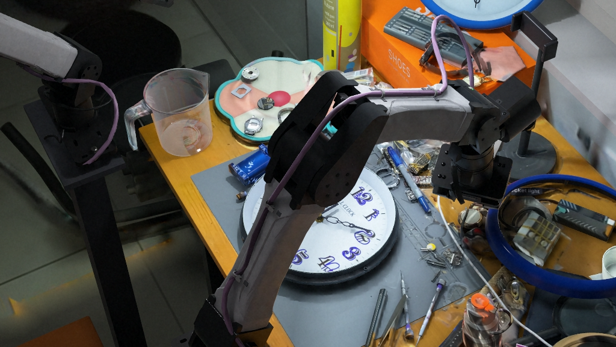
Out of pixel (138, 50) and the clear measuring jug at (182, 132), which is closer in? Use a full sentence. For pixel (138, 50) versus the clear measuring jug at (182, 132), closer to the camera is the clear measuring jug at (182, 132).
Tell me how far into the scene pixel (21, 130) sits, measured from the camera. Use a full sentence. The distance between the lens and pixel (21, 130) is 301 centimetres.
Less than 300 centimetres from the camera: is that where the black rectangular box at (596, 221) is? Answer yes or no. Yes
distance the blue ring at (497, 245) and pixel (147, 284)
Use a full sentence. The distance of the blue ring at (497, 245) from pixel (147, 284) is about 132 centimetres.
